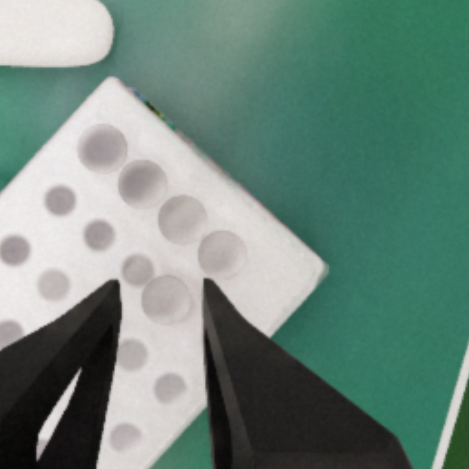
Tell me how much farther the gripper must advance to line up with point (262,246). Answer in millimetres. Just the number.
=> 31
I'm trying to aim at point (88,175) — tell me the sideways and up/down shift. Answer in millimetres.
=> left 32 / up 25
Is the gripper going to be short of point (88,175) even after moving 96 millimetres in the direction it points? (Y/N)
=> N
Hey, is the hand aimed at point (262,246) to within about 20 millimetres? (Y/N)
=> N
how far do I still have to push forward to be even with point (75,17)
Answer in millimetres. Just the number.
=> 87
Gripper pointing at point (75,17) with under 50 millimetres of offset from its axis? (Y/N)
=> N
